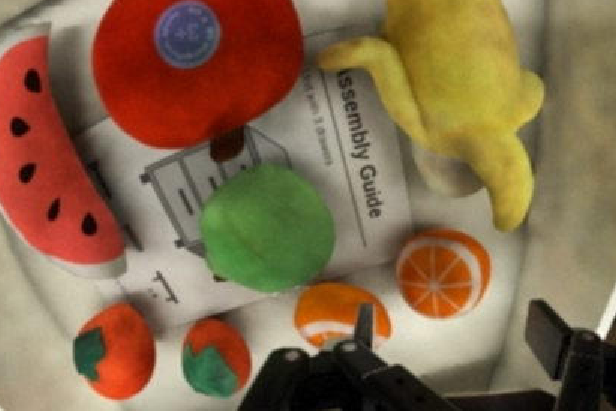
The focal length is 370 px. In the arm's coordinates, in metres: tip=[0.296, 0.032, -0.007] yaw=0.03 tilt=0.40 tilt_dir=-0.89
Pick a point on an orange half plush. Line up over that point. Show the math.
Orange half plush: pixel (439, 278)
Spot straight below the gripper: (421, 264)
Offset right in the picture ≈ 0.008 m
Offset up in the picture ≈ -0.004 m
Picture right, in the arm's axes = (cos(yaw), sin(yaw)) = (cos(0.03), sin(0.03)) = (1.000, 0.030)
Picture up, in the arm's axes = (-sin(yaw), cos(yaw)) = (-0.030, 1.000)
Move = offset right · picture right + offset up · picture up = 0.008 · (1.000, 0.030) + (-0.004) · (-0.030, 1.000) = (0.008, -0.004) m
New position = tip + move = (0.296, 0.032) + (0.008, -0.004) = (0.304, 0.028) m
Distance to move = √(0.008² + (-0.004)²) = 0.009 m
Lined up before the move (within 0.02 m)? 0.009 < 0.02, so yes
